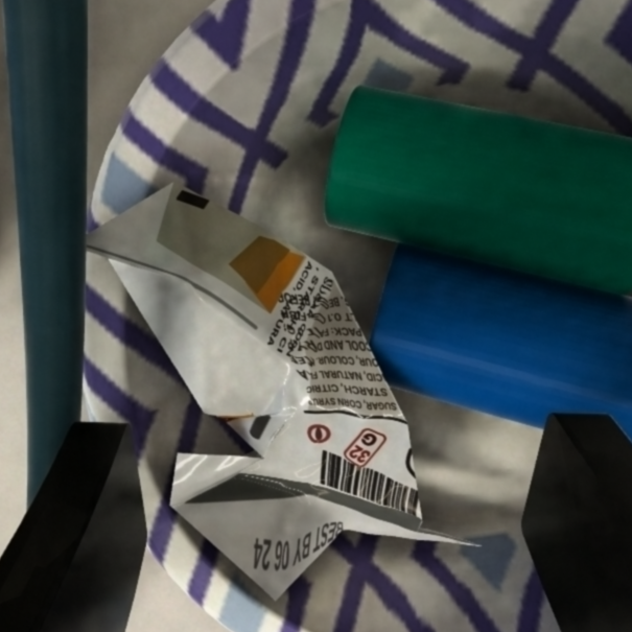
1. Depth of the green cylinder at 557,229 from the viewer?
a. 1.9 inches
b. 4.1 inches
b
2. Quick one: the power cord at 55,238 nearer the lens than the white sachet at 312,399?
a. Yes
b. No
a
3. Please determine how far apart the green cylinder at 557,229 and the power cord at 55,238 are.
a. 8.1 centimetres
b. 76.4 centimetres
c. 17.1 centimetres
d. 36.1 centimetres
a
